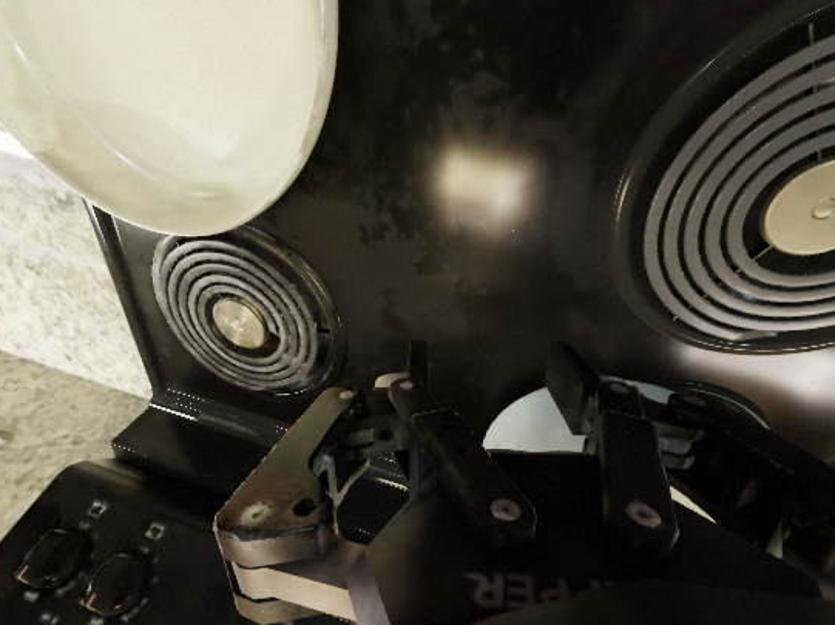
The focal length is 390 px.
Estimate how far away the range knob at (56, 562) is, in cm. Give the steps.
Actual size ~ 4.3 cm
Edge pixels: (36, 544), (69, 575)
Size in pixels = sqrt((69 - 36)**2 + (575 - 544)**2) = 45 px
Depth = focal length * actual size / size in pixels = 390 * 4.3 / 45 = 37.3 cm
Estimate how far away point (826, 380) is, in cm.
29.9
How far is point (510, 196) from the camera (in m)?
0.283
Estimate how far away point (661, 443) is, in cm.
11.8
